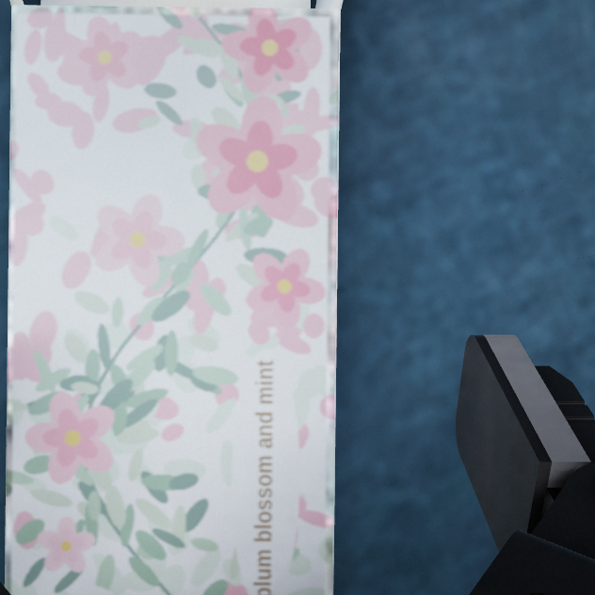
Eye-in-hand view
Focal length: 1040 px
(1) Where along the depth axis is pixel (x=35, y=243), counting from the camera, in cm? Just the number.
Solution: 17.9
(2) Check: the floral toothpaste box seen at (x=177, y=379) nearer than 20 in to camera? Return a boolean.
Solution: True
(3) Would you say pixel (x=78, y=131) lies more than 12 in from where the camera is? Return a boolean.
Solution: False
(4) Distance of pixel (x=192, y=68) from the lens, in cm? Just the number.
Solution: 18.2
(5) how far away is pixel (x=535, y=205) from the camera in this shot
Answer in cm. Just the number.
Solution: 23.4
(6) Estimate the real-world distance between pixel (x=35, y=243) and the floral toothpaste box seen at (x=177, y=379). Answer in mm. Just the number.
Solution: 35
